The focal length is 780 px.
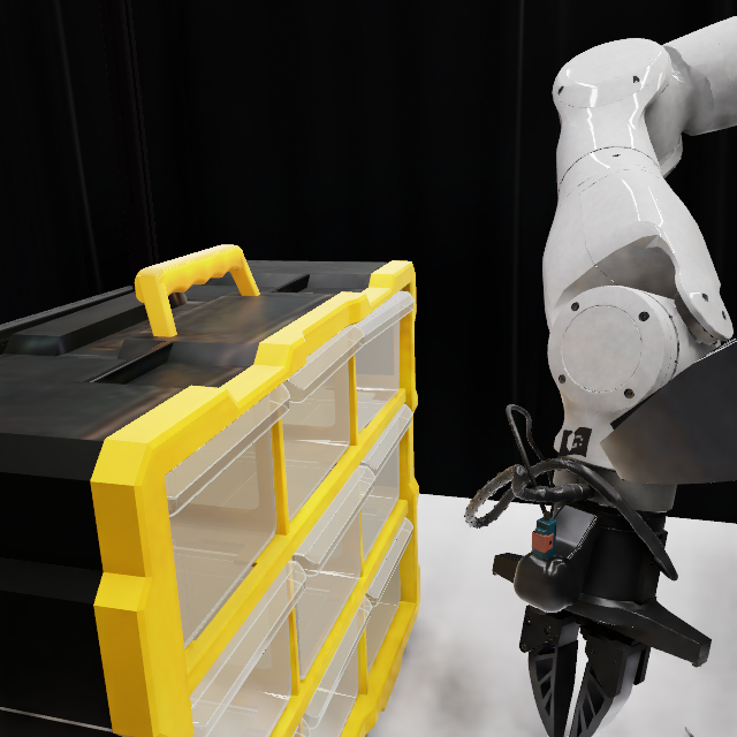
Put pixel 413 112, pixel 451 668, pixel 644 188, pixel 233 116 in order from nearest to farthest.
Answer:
pixel 644 188 < pixel 451 668 < pixel 413 112 < pixel 233 116

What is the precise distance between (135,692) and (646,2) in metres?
2.161

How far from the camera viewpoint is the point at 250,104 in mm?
2178

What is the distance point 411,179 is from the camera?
2.039 meters

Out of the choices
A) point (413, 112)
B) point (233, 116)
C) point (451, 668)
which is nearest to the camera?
point (451, 668)

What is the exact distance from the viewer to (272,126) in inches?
85.69

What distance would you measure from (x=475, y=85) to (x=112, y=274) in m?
1.131

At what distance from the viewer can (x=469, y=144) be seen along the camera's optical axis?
6.488 ft

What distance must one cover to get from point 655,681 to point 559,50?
1.705 m

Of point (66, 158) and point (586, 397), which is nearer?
point (586, 397)

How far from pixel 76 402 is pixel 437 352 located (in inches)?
73.23

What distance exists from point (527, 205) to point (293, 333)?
1.734 meters

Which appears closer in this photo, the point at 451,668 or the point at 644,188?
the point at 644,188

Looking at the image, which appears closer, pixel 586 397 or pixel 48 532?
pixel 48 532

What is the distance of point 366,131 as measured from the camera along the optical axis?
6.734 feet

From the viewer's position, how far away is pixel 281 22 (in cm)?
207.5

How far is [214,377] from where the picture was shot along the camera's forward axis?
34.7cm

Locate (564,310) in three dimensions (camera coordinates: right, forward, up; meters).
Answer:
(0.121, 0.483, 0.036)

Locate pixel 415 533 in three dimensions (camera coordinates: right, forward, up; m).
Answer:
(0.038, 0.647, -0.136)

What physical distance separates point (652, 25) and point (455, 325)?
0.913 meters

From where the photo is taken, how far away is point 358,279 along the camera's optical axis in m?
0.543

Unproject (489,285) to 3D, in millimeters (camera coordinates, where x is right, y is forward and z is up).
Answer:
(314, 2026, 216)

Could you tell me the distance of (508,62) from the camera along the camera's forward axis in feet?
6.127
